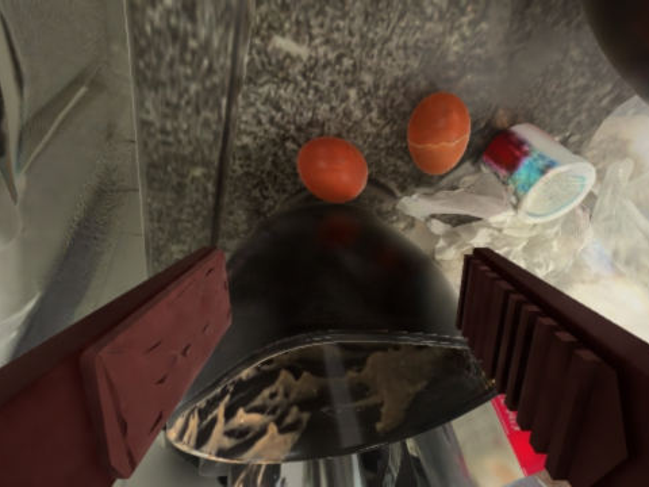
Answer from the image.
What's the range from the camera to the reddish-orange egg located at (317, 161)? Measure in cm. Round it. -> The reddish-orange egg located at (317, 161) sits about 21 cm away.
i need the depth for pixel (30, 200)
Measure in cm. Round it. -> 63 cm from the camera.
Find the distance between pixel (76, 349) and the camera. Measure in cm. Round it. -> Somewhere near 4 cm.
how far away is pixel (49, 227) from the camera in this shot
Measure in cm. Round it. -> I'd say 64 cm.
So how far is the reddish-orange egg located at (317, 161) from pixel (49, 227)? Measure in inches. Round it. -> About 28 in, straight-line.
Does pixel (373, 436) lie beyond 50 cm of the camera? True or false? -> False
